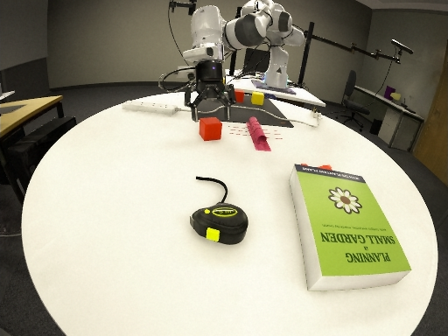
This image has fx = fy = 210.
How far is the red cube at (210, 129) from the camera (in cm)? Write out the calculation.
True size ≈ 6.3 cm
Edge pixels: (199, 129), (222, 129)
Size in pixels = 222 - 199 = 23 px
Distance from the camera = focal length · true size / size in pixels = 210 · 6.3 / 23 = 57.5 cm
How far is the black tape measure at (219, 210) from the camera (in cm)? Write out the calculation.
True size ≈ 7.0 cm
Edge pixels: (200, 208), (246, 215)
Size in pixels = √((246 - 200)² + (215 - 208)²) = 47 px
Distance from the camera = focal length · true size / size in pixels = 210 · 7.0 / 47 = 31.3 cm
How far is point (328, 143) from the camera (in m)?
0.662
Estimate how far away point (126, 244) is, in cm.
27.1
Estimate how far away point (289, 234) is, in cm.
32.0
